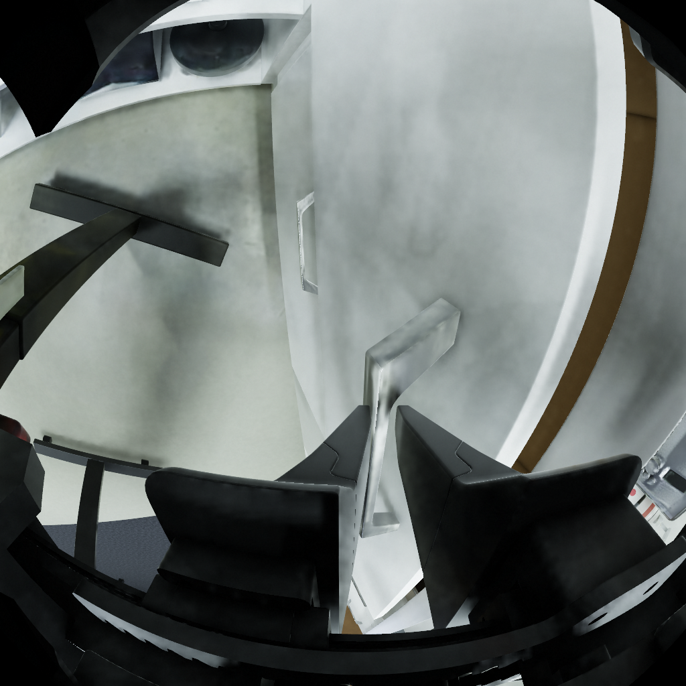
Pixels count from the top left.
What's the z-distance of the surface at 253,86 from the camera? 60.4 centimeters.
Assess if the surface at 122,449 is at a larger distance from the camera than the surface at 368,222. Yep.
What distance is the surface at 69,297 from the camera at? 29.6 centimeters.
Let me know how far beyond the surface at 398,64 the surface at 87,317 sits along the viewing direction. 65.8 centimeters.
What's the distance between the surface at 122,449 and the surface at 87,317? 62.5 centimeters.
